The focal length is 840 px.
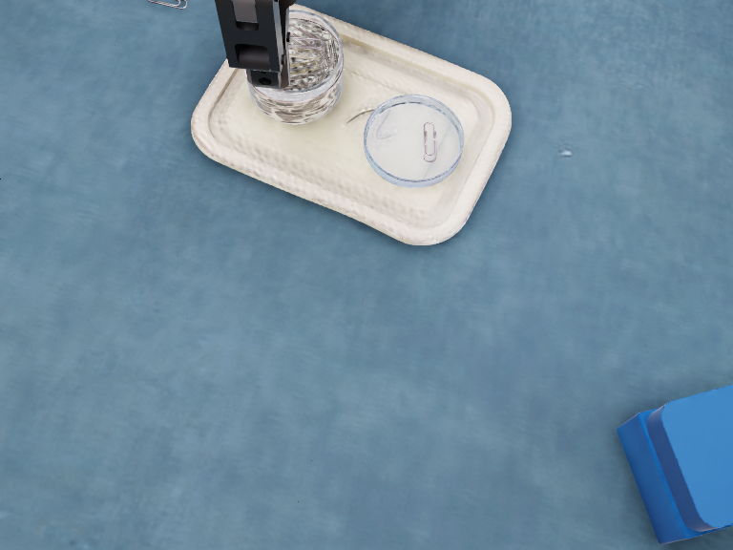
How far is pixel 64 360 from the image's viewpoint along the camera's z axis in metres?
0.468

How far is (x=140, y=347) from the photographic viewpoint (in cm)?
47.2

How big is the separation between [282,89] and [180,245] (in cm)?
11.0

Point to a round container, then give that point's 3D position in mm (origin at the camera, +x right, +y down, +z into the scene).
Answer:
(301, 104), at (-39, -101, 497)

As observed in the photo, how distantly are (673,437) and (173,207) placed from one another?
1.001 feet

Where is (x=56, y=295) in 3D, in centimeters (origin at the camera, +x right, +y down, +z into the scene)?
(-17.7, 1.2, 48.2)

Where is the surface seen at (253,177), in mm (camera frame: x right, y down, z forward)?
(-68, -59, 510)

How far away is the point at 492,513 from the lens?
442 mm

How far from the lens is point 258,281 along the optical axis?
488 mm

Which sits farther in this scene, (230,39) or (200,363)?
(200,363)

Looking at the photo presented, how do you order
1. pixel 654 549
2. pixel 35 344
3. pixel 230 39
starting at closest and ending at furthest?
pixel 230 39
pixel 654 549
pixel 35 344

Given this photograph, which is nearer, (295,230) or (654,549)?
(654,549)

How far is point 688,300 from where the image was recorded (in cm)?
48.9

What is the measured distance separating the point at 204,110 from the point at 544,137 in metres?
0.213

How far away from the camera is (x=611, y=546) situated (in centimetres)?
43.7

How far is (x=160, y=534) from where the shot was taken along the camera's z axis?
43.5cm

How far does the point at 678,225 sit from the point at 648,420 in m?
0.141

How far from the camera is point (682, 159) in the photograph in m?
0.523

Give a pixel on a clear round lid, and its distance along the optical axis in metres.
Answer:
(387, 127), 0.519 metres
